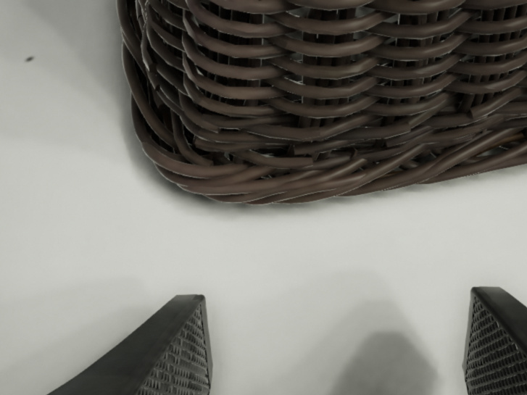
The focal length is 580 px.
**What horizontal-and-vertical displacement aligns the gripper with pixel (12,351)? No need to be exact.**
3 in left, then 1 in down.

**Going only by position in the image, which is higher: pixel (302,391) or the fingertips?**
The fingertips.

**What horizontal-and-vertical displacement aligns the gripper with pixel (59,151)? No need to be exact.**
3 in left, then 1 in up.

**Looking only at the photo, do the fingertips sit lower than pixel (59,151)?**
Yes.

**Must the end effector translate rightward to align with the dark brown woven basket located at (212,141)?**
No.

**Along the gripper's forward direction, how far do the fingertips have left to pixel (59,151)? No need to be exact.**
2 in.

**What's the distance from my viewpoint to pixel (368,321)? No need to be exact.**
6 in.

